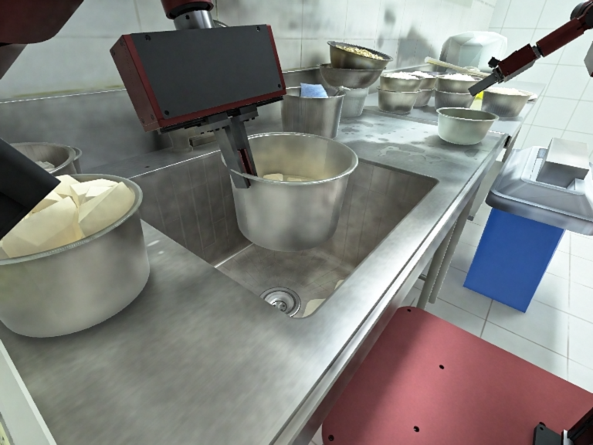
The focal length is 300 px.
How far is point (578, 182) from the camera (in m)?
1.070
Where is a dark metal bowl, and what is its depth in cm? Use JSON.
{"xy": [353, 79], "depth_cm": 104.7}
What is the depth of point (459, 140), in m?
0.874
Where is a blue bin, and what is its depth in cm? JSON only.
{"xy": [513, 229], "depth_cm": 118.4}
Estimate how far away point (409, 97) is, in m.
1.170
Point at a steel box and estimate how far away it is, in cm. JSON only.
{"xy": [557, 158], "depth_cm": 115.6}
